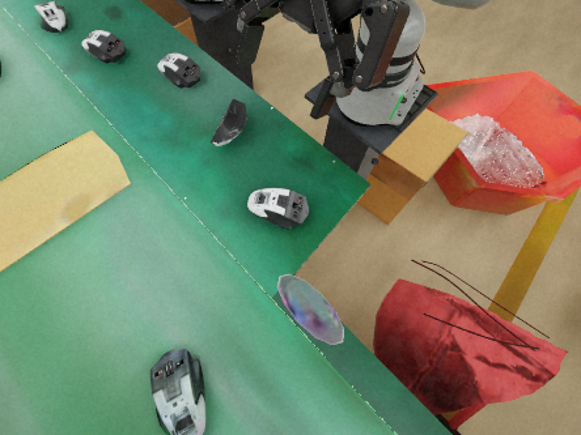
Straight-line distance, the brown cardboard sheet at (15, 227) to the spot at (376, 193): 1099 mm.
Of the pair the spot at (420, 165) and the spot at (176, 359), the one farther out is the spot at (420, 165).
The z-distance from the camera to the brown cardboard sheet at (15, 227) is 614 mm.
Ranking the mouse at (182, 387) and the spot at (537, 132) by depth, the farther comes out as the spot at (537, 132).
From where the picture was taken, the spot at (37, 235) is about 610 mm away.
